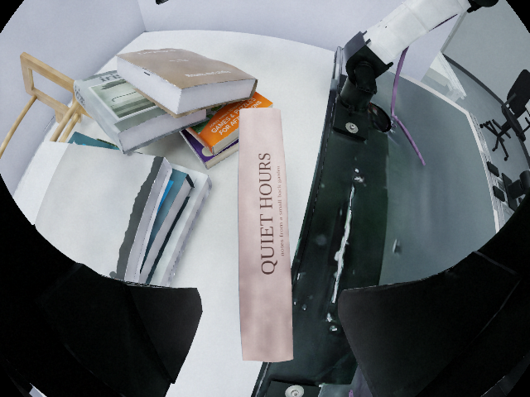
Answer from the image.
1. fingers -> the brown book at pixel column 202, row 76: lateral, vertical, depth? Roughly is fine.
Left 8 cm, up 15 cm, forward 20 cm
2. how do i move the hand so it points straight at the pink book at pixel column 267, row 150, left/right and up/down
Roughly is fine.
Right 0 cm, up 5 cm
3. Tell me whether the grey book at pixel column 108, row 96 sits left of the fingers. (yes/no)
Yes
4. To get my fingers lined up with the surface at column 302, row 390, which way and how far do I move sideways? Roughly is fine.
Right 5 cm
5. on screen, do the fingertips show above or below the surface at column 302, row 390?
Above
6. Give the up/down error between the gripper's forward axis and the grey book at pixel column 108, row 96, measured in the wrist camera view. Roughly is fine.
Up 14 cm
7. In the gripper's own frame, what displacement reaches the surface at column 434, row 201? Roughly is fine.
Right 34 cm, down 4 cm, forward 25 cm
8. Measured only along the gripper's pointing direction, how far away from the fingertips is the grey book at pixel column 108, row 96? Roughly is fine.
18 cm
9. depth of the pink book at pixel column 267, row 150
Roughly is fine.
18 cm
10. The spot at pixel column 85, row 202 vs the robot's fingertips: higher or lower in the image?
Higher
